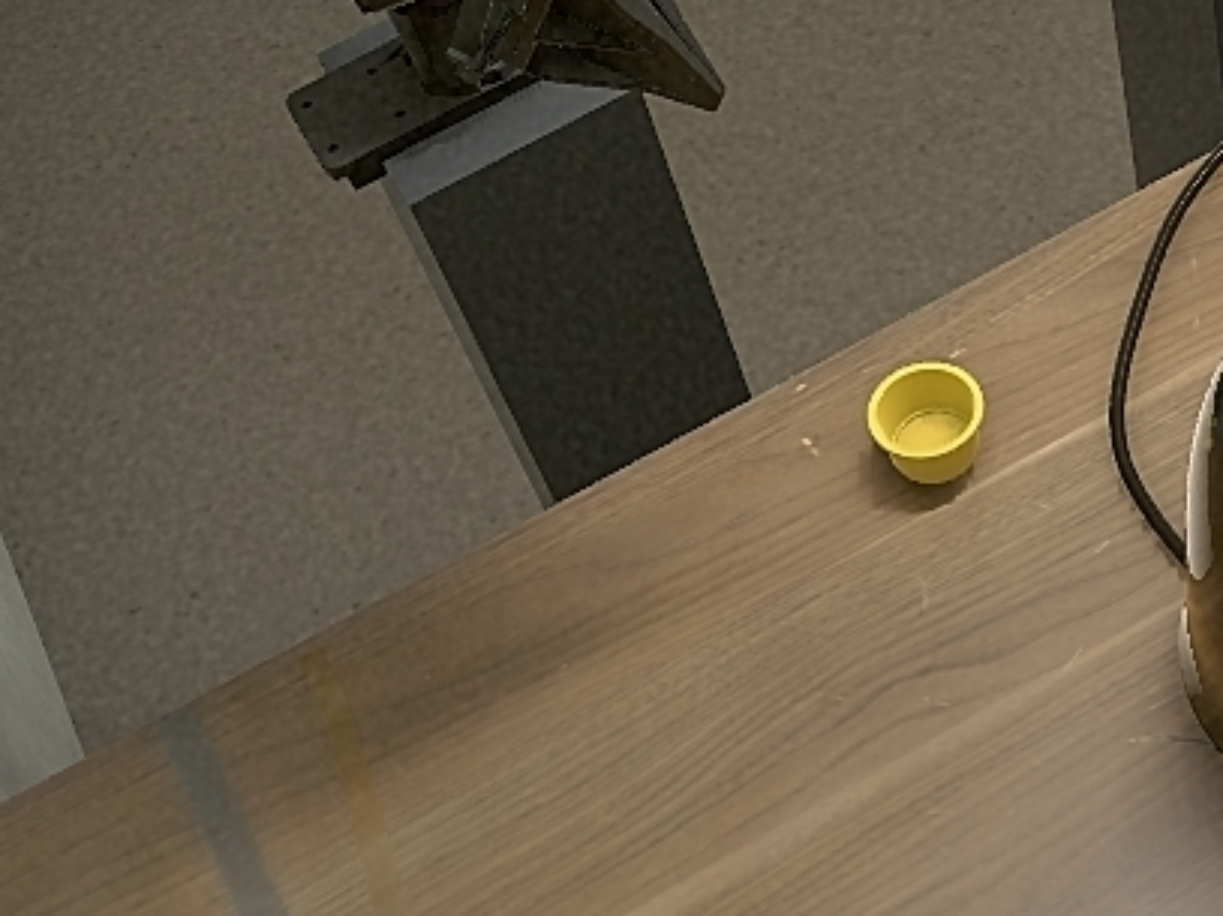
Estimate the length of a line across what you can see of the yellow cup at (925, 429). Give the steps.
Real size ≈ 5.7 cm
Edges: (925, 363), (925, 482)
Size in the image = 482 - 363 = 119 px
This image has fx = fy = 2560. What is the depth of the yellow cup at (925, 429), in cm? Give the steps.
Depth = focal length × real size / size in the image = 2560 × 5.7 / 119 = 122.6 cm
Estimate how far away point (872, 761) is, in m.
1.12
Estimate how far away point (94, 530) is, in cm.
238.2
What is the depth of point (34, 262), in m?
2.60
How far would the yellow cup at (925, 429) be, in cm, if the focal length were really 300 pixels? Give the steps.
Depth = focal length × real size / size in the image = 300 × 5.7 / 119 = 14.4 cm
